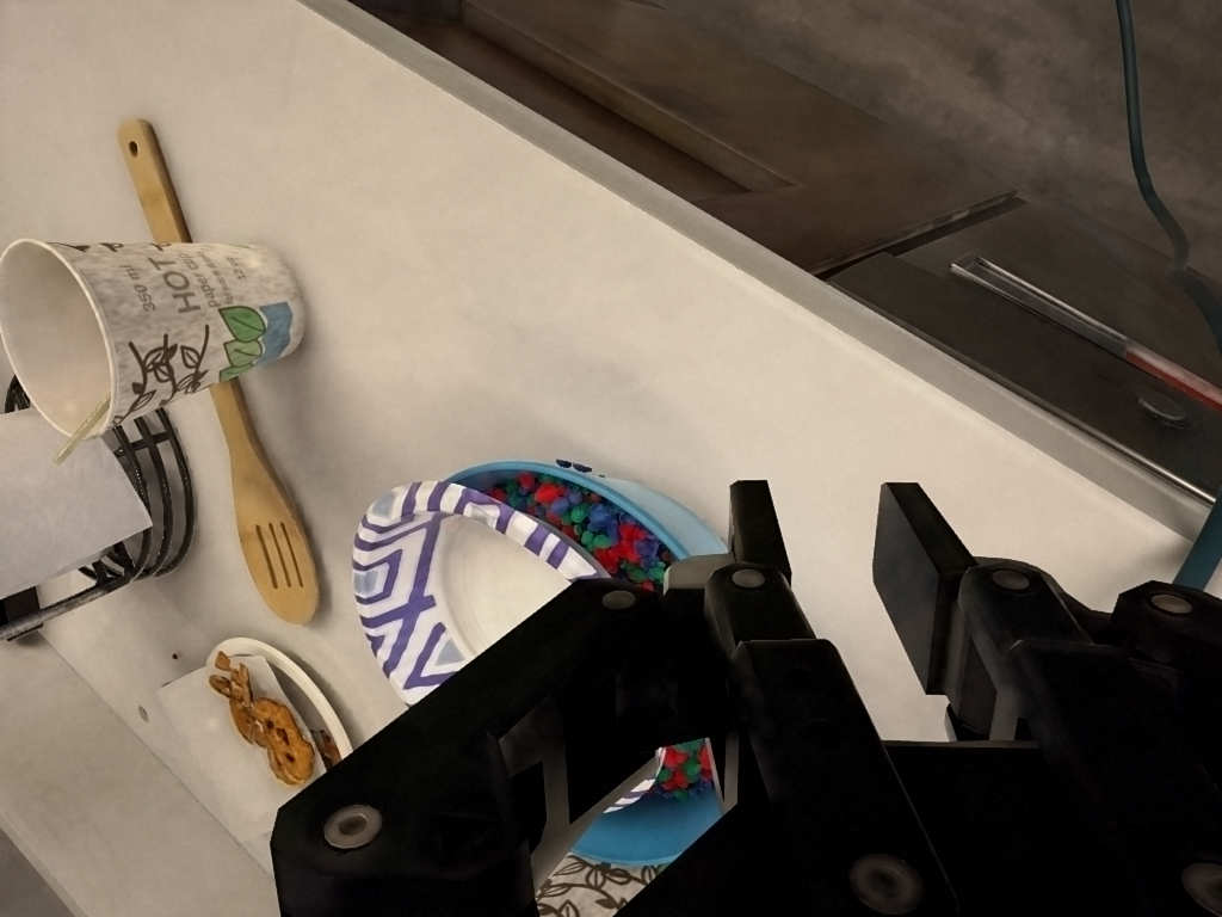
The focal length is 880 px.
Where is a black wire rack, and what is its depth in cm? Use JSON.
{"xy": [149, 439], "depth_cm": 54.7}
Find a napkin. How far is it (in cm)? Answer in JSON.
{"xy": [252, 802], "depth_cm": 59.7}
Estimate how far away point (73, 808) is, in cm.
65.9
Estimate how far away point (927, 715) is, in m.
0.346
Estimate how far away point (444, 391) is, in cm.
42.9
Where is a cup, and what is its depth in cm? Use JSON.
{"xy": [220, 303], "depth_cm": 41.5}
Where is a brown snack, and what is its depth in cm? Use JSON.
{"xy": [292, 748], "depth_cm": 56.7}
